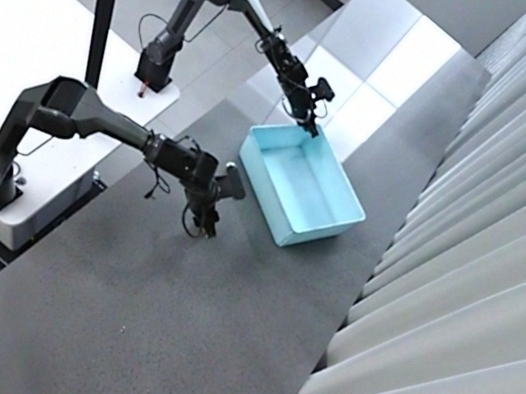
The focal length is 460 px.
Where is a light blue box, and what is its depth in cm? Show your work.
Pixel: (321, 194)
Edges: (277, 125), (323, 237)
Apparent size = sqrt((323 - 277)**2 + (237 - 125)**2) = 121 px
True size ~ 33.3 cm
Distance = focal length * true size / apparent size = 460 * 33.3 / 121 = 126.6 cm
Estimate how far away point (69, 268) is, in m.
0.989
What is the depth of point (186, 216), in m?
1.147
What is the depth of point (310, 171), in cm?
136.2
